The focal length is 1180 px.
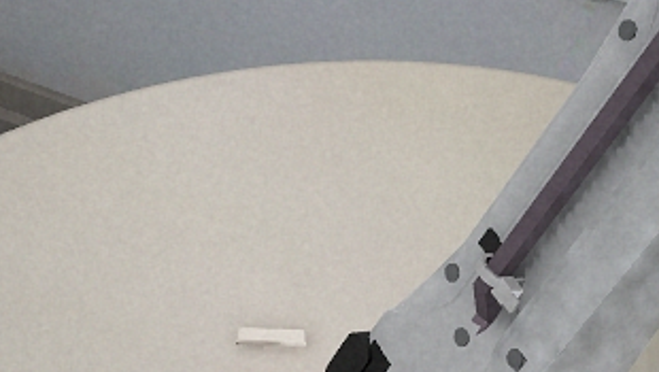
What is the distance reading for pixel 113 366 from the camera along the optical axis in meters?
0.583

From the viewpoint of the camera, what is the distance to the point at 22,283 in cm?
61.4

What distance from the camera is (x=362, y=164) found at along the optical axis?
0.676 metres

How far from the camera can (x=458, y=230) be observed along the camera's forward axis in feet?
2.123

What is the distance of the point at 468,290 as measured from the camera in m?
0.321

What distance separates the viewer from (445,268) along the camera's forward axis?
0.329 meters

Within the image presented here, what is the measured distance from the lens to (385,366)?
34.5cm

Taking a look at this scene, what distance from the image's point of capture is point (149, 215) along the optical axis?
64.6cm

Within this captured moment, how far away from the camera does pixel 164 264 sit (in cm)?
62.5

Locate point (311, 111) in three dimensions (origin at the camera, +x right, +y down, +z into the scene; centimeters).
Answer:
(-1.0, -4.4, 70.2)
